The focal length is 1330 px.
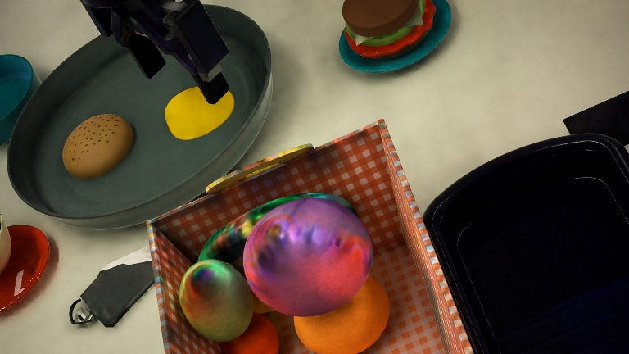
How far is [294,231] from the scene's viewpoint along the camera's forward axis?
0.82 meters

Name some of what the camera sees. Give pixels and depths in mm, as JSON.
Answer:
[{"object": "toy burger tomato", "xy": [405, 42], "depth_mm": 1083}, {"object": "toy burger cheese slice", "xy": [187, 120], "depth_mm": 1138}, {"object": "toy burger top bun", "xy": [86, 146], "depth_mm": 1136}, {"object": "purple toy", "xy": [319, 276], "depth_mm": 821}]

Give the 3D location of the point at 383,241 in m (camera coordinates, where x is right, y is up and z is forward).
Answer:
(0.049, -0.046, 0.953)

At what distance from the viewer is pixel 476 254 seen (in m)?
0.93

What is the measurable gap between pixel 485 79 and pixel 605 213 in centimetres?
18.5

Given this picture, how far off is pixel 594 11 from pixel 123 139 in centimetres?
40.5

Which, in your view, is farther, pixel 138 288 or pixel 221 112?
pixel 221 112

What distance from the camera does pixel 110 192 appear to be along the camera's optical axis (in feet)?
3.65

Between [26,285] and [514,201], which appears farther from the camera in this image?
[26,285]

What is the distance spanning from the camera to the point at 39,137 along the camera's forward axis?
3.920ft

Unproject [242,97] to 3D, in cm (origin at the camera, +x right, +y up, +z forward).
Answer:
(-6.1, 6.7, 113.2)

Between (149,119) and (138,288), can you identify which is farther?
(149,119)

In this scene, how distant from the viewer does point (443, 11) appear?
3.631ft

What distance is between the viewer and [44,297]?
1068 millimetres

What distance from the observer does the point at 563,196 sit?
931 millimetres

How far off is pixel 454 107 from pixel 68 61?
1.259 feet

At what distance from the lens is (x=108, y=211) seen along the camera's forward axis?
1.10 m

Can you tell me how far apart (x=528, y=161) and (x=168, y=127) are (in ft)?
1.15
